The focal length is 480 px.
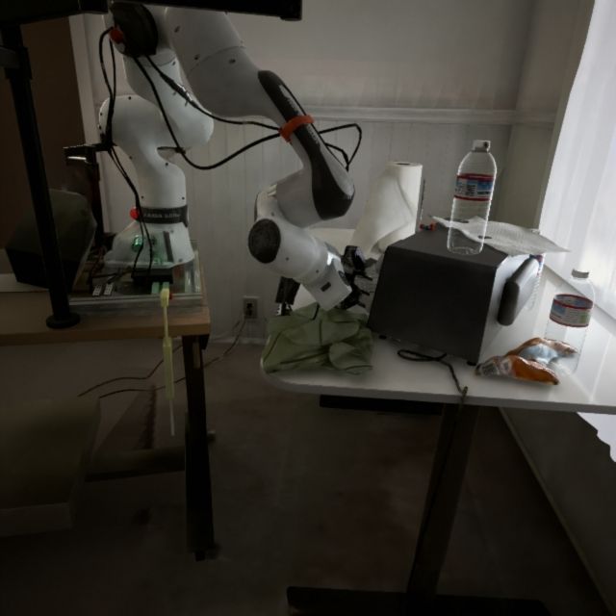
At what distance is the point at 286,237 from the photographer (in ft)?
2.513

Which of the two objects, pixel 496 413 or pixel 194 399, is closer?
pixel 194 399

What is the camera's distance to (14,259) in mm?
1135

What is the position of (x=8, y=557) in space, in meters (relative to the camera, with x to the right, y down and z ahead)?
(-0.837, 0.697, 1.344)

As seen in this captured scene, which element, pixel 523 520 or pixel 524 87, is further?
pixel 524 87

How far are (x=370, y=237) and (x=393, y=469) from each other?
2.733 ft

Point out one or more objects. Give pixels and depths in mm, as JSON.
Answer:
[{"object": "orange snack bag", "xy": [512, 367], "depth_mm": 850}, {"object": "paper towel", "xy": [520, 241], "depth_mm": 978}, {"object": "water bottle", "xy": [464, 233], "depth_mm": 851}, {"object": "power cord", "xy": [437, 359], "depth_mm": 900}, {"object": "green towel", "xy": [322, 336], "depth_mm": 854}]

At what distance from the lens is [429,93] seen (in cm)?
212.1

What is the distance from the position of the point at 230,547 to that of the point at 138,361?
1244 mm

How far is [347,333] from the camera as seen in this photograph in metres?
0.881

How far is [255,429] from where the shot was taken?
191.0 cm

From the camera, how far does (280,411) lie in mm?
2030

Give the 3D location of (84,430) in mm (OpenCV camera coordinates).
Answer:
(-677, 371, 1457)

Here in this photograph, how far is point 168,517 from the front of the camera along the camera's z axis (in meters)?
1.492

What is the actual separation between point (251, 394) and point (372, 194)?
1.077 metres

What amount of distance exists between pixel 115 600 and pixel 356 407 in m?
1.109

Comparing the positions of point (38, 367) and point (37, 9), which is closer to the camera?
point (37, 9)

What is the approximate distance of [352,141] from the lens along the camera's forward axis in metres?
2.222
